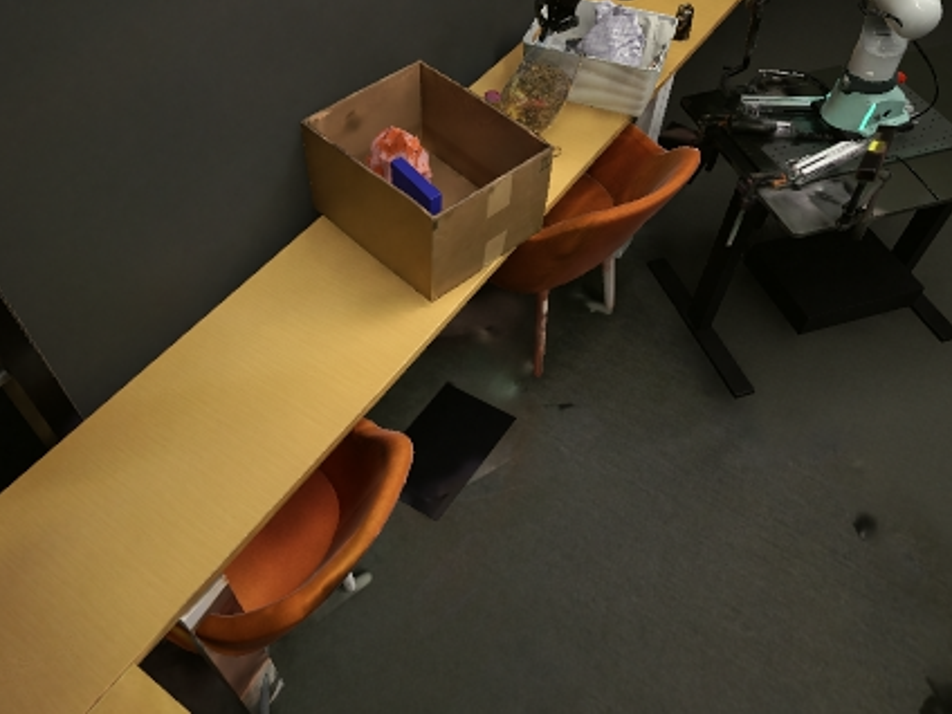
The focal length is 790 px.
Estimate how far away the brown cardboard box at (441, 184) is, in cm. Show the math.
Physical span ≈ 54.9 cm
Edges: (337, 101), (516, 244)
Apparent span = sqrt((516 - 337)^2 + (244 - 101)^2) = 229 px
Distance from the camera = focal length * physical span / apparent span = 790 * 54.9 / 229 = 189.4 cm
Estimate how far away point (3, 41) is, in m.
1.188
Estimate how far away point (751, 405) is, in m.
2.541
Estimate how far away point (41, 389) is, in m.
1.579
